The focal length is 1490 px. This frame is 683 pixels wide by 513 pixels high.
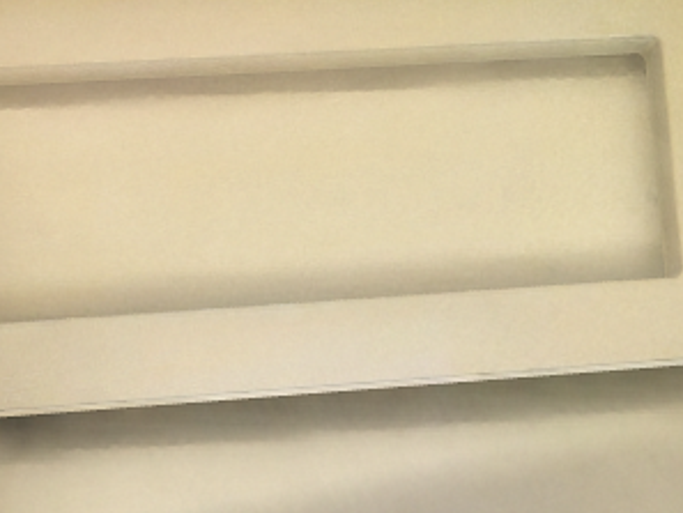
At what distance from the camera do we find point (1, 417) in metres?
0.42

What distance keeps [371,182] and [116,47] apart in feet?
0.26

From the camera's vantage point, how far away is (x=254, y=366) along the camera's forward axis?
1.319ft

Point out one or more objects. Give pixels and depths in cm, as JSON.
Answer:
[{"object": "small white tray", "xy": [178, 210], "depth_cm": 42.4}]

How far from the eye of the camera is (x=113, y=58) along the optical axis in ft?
1.35

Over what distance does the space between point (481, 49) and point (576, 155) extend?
42 mm

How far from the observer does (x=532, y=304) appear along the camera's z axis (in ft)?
1.34

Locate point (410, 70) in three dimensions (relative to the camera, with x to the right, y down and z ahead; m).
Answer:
(0.020, -0.054, 0.435)

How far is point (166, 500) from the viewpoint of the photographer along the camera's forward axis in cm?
42.2

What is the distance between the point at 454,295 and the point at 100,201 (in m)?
0.10

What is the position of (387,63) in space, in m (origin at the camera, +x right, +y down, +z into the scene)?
(0.013, -0.055, 0.432)

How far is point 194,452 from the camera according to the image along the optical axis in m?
0.42

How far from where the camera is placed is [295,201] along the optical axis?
0.43m

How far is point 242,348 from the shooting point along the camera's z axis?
0.40 m
